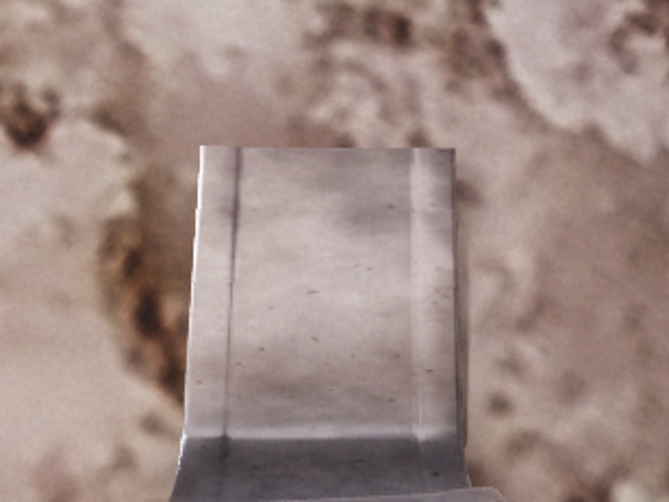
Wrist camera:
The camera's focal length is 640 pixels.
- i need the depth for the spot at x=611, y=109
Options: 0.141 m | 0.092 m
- 0.141 m
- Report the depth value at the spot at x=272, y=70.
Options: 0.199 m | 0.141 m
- 0.141 m
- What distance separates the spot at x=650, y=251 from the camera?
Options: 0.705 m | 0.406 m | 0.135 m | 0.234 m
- 0.135 m
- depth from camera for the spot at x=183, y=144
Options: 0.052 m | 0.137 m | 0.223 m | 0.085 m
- 0.137 m
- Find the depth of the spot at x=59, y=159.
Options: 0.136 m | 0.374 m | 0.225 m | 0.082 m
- 0.136 m
